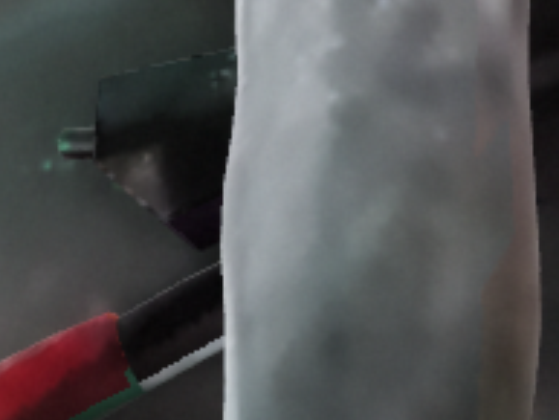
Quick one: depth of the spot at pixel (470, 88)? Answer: 10cm
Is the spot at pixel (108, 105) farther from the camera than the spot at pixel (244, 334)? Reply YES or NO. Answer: YES
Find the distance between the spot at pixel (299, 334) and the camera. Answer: 10cm
